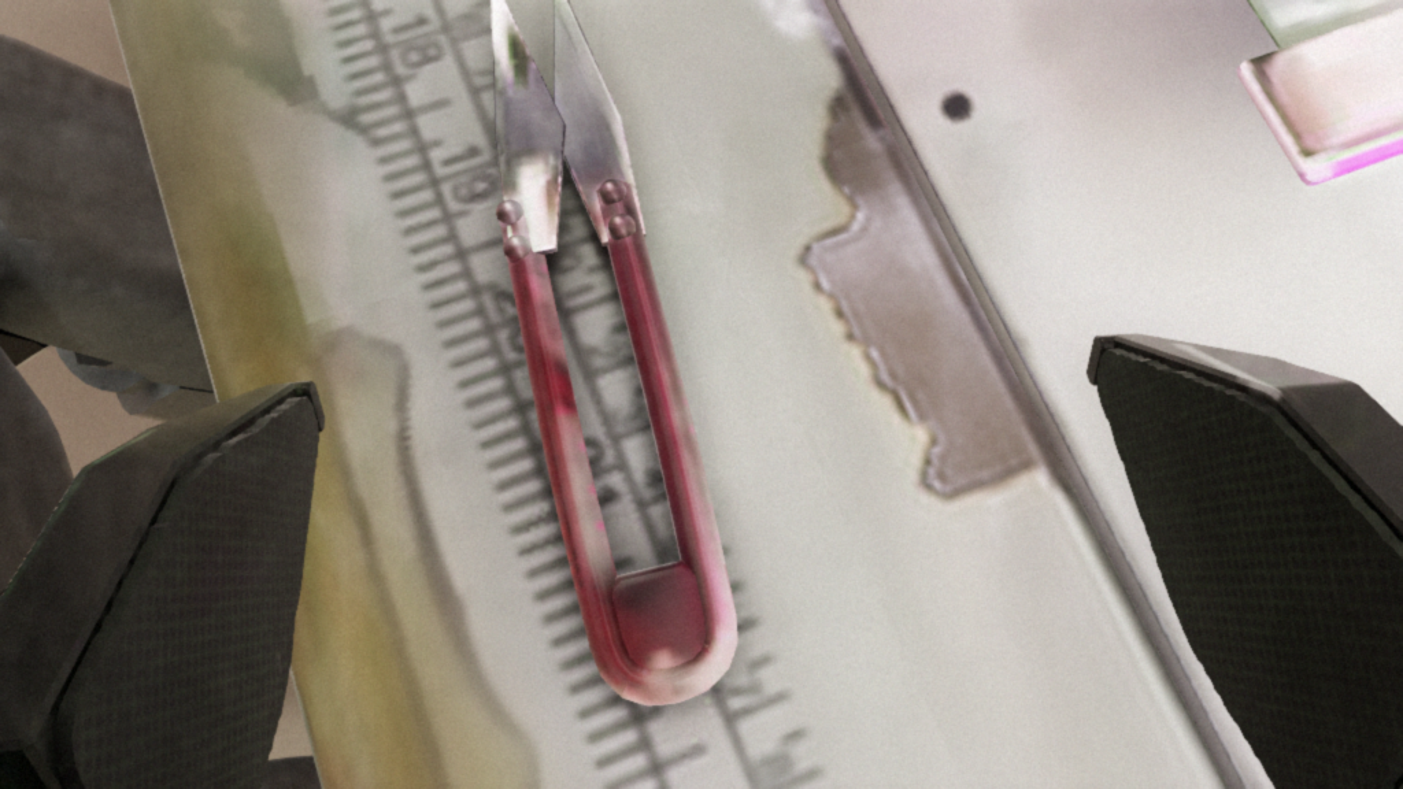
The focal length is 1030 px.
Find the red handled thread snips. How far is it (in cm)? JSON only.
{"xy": [695, 636], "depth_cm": 12.7}
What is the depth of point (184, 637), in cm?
7.4
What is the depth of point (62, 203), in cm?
29.3
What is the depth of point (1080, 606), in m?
0.14
